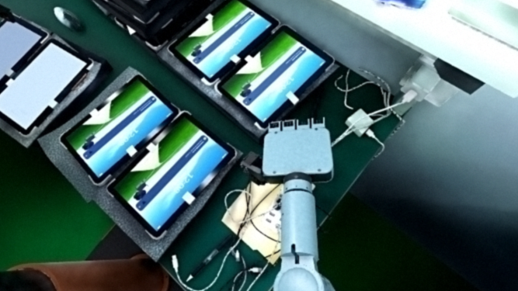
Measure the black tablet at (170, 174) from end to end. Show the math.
Actual size ~ 24.2 cm
Endpoints: (131, 214), (213, 132)
Size in pixels = sqrt((213 - 131)**2 + (214 - 132)**2) = 116 px
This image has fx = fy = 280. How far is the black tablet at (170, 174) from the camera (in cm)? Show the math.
Distance = focal length * actual size / size in pixels = 280 * 24.2 / 116 = 58.4 cm
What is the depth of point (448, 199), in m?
0.859
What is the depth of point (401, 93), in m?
0.639
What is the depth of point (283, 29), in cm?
70.8
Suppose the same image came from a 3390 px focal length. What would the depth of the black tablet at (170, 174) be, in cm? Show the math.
Distance = focal length * actual size / size in pixels = 3390 * 24.2 / 116 = 707.2 cm
